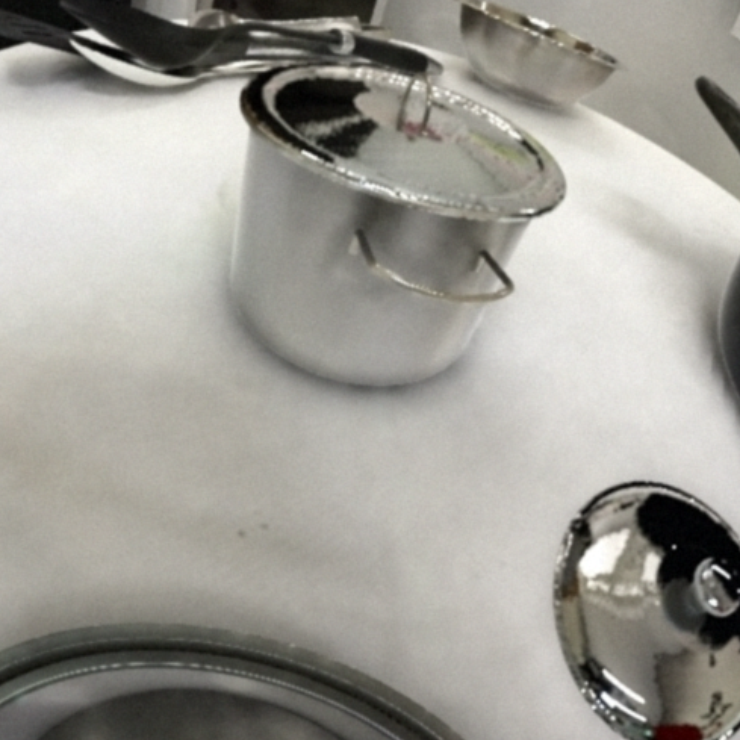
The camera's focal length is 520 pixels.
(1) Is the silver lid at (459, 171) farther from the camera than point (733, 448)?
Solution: No
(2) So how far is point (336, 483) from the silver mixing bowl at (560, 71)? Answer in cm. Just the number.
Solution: 44.0
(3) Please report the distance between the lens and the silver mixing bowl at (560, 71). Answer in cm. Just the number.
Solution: 39.7
